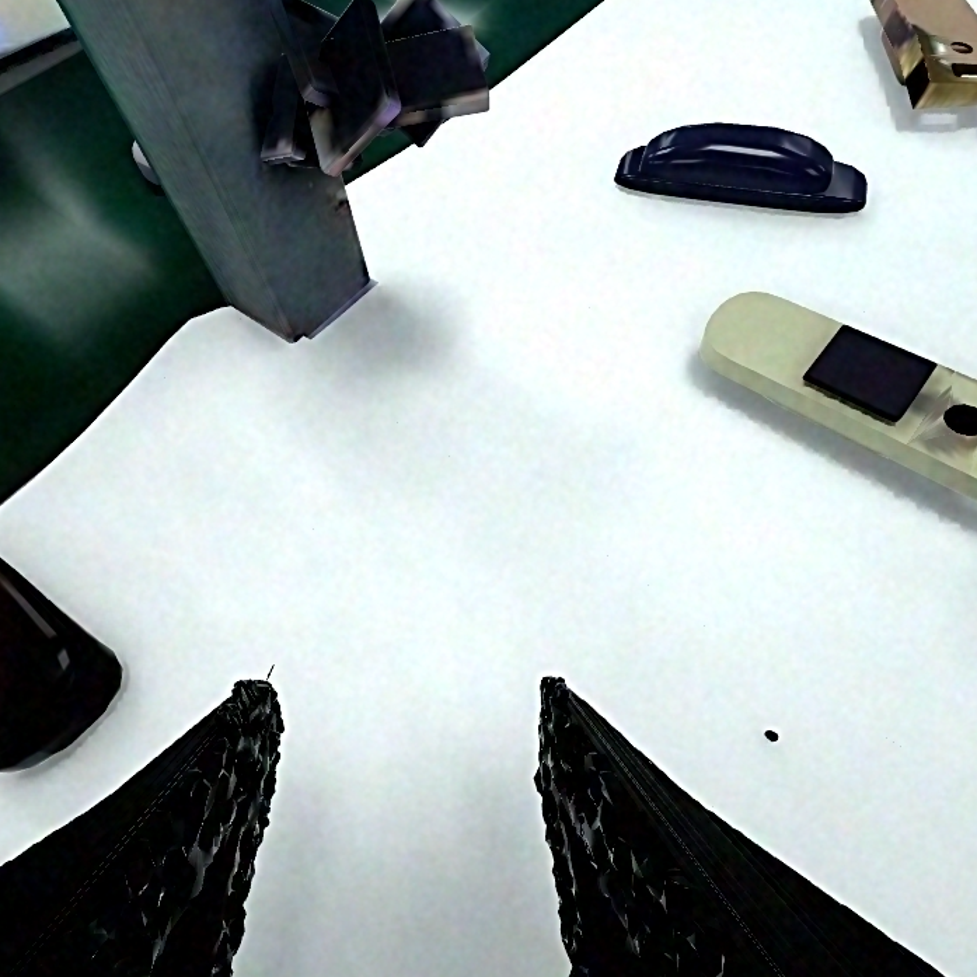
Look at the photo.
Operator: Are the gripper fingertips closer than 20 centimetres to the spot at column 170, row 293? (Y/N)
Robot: N
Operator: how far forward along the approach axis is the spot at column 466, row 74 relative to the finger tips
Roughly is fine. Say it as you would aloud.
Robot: ten centimetres
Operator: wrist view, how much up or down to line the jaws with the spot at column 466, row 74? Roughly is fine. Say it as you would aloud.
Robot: eleven centimetres up
